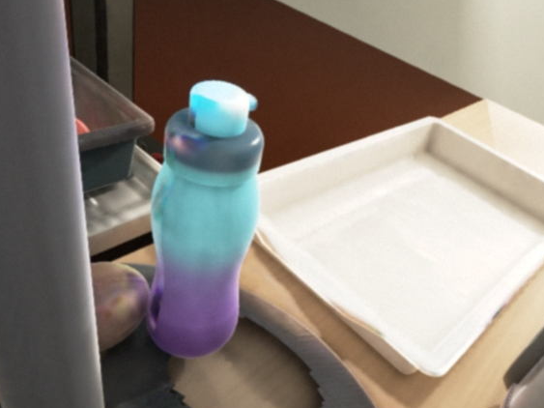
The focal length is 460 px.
Operator: How far into the scene is the white tray at 420,268, counting from the camera?
A) 1189 mm
B) 2442 mm
C) 5017 mm
D) 579 mm
Robot: D)
Operator: How far into the scene is the point at 238,215, counting from the camera?
A) 530 mm
B) 914 mm
C) 307 mm
D) 178 mm
Robot: C)
Operator: How far into the scene is the point at 198,323, counting from the camera?
A) 97 mm
B) 187 mm
C) 363 mm
Robot: C)
